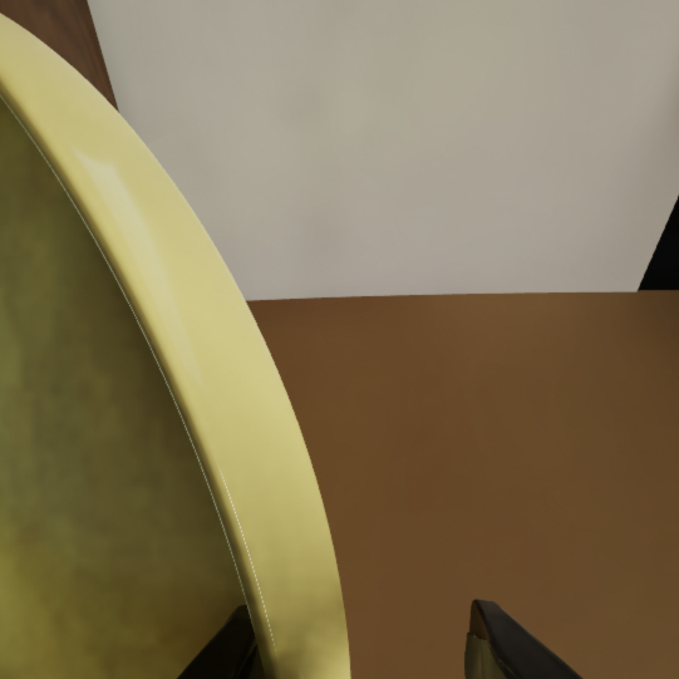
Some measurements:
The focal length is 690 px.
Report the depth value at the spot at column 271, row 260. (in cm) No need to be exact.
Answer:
54
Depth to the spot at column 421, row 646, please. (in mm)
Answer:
388
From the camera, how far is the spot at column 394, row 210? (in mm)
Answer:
494
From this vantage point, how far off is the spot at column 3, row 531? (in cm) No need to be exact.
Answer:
14
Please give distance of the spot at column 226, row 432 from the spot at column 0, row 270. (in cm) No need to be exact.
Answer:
7
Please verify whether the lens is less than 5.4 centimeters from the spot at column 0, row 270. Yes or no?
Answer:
no
